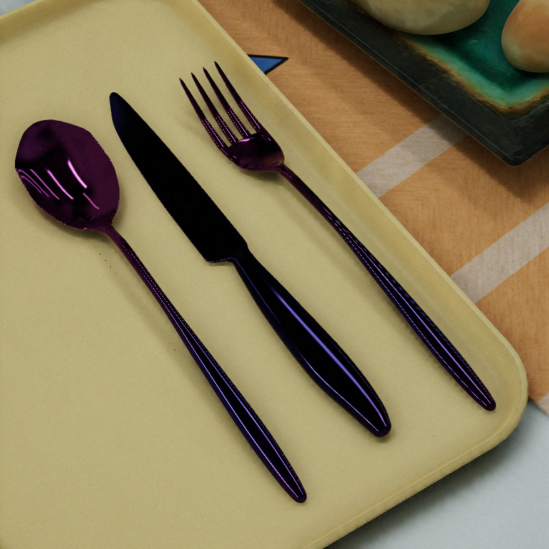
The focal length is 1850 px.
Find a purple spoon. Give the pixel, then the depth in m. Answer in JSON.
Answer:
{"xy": [43, 158], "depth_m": 0.806}

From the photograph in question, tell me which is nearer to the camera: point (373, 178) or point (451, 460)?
point (451, 460)

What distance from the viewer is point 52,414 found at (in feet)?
2.410

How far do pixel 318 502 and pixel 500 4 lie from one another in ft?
0.935

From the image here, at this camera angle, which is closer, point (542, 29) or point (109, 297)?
point (109, 297)

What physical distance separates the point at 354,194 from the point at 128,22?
15.0 cm

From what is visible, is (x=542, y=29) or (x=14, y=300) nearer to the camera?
(x=14, y=300)

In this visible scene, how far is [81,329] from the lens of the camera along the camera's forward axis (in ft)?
2.494

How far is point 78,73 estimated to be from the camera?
0.849 metres

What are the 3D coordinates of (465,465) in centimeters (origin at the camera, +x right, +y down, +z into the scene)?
(7.5, 7.5, 72.9)

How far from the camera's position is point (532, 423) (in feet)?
2.433

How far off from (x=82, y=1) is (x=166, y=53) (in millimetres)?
51

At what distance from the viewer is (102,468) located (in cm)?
72.0

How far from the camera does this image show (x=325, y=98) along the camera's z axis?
847 mm

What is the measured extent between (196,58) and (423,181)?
0.124 m

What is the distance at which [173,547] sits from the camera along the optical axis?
69.9 centimetres

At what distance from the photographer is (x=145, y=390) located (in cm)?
74.2

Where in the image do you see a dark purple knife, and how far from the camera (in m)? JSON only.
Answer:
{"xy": [191, 198], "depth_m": 0.800}

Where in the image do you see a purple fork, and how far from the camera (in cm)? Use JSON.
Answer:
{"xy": [247, 150], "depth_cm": 81.8}

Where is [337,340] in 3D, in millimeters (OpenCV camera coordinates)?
(26, 27, 759)
